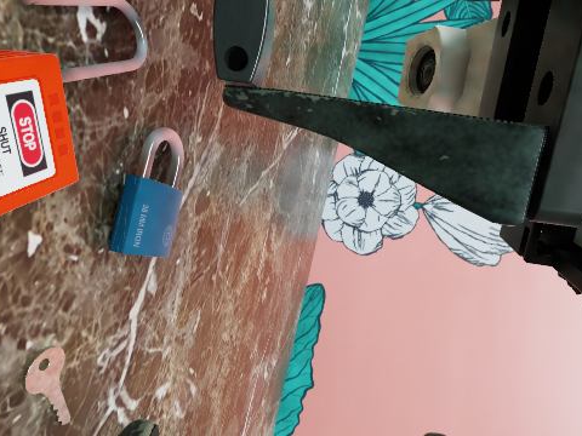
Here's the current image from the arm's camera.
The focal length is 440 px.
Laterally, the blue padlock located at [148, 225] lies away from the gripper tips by 6.2cm left.
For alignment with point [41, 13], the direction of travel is left.
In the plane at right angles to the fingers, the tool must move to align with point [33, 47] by 8.2cm left and 7.1cm up.
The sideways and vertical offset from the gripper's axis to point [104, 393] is 8.7cm left and 8.3cm down.
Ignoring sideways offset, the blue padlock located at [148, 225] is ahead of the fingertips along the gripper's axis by 10.8cm.
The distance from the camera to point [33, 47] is 14.1cm.
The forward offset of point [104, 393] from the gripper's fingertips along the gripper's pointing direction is 8.6cm.
